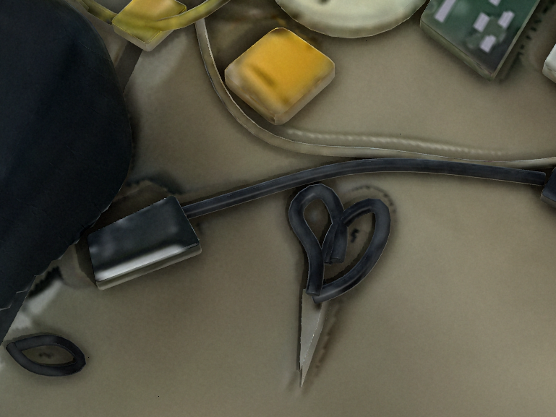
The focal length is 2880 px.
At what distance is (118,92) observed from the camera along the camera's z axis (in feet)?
5.51

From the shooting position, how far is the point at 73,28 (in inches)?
65.81

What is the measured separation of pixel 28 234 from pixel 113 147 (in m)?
0.07

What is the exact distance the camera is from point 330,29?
1691 millimetres

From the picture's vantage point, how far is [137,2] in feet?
5.53

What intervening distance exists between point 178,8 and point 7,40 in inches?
4.15

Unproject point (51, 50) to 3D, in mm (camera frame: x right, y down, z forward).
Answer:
(-130, -90, 1652)

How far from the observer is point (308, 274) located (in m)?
1.66

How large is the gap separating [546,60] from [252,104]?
173 millimetres

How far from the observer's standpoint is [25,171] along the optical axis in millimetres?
1629

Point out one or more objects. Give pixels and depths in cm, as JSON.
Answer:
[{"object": "small yellow block", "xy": [285, 85], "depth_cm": 167.0}, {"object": "black scissors", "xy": [314, 317], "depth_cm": 165.7}, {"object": "cable", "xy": [309, 148], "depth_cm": 167.9}, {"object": "black charger", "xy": [124, 251], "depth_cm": 164.8}]

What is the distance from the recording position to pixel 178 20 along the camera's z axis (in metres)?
1.68

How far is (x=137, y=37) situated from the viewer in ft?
5.52

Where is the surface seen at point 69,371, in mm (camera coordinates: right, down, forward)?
(-119, 93, 1652)
